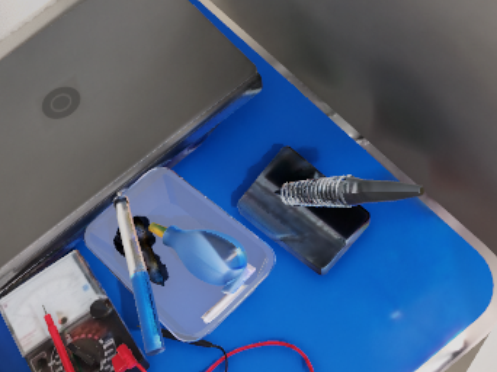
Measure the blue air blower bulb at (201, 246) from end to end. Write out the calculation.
True span ≈ 9.3 cm
Opposite edges: (172, 225), (245, 280)
Apparent span = √((245 − 172)² + (280 − 225)²) = 91 px
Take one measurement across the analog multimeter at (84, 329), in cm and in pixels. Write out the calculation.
True span ≈ 10.0 cm
Opposite edges: (27, 365), (117, 310)
Apparent span = √((117 − 27)² + (365 − 310)²) = 105 px
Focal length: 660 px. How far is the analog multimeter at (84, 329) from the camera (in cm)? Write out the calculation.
Depth = focal length × true span / apparent span = 660 × 10.0 / 105 = 62.9 cm
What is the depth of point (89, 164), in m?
0.693
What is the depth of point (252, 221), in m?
0.670
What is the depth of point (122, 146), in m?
0.694
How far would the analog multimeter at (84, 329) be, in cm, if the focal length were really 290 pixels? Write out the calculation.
Depth = focal length × true span / apparent span = 290 × 10.0 / 105 = 27.6 cm
